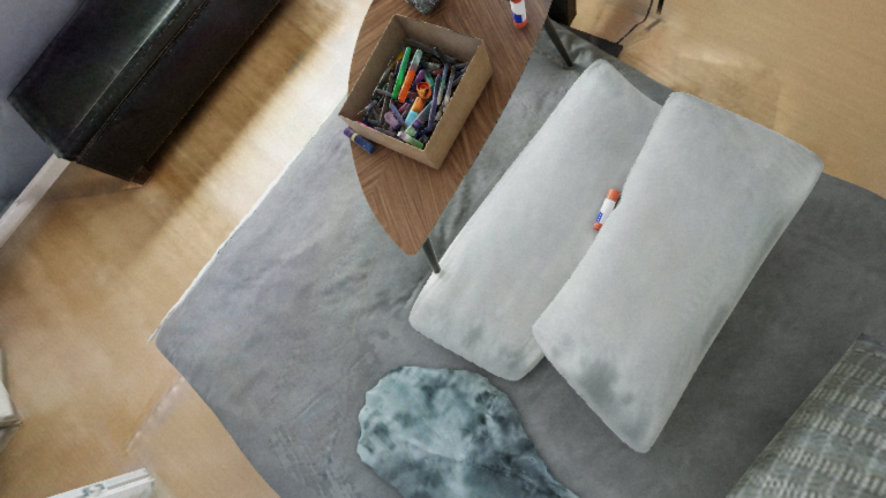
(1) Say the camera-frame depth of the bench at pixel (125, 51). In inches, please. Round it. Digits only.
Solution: 79
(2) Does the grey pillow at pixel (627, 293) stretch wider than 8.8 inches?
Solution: yes
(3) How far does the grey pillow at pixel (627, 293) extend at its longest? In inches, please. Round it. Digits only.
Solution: 28
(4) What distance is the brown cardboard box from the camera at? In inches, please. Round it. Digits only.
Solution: 41
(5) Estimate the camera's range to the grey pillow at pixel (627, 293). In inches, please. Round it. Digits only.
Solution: 44
